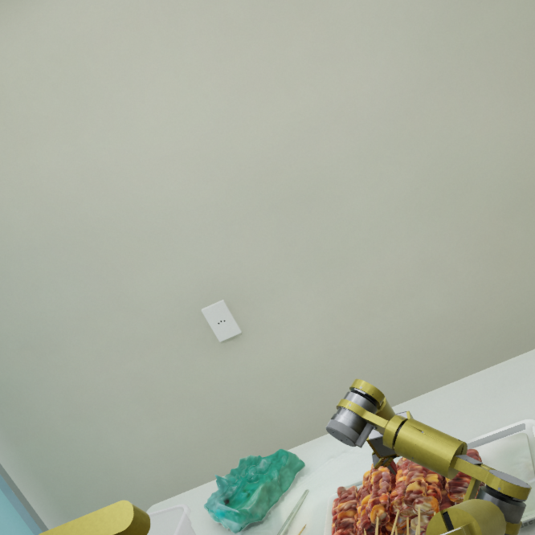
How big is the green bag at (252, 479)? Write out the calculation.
True span ≈ 24.3 cm
Edges: (217, 522), (279, 449)
Span in pixels = √((279 - 217)² + (522 - 449)²) = 96 px
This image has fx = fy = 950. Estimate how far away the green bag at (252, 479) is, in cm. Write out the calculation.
Distance from the camera = focal length · true span / span in pixels = 950 · 24.3 / 96 = 240.5 cm
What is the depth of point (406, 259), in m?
2.715
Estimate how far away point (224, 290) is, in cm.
275.0
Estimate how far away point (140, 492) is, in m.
3.027
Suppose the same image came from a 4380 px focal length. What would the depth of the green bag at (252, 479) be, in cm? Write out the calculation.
Distance from the camera = focal length · true span / span in pixels = 4380 · 24.3 / 96 = 1108.7 cm
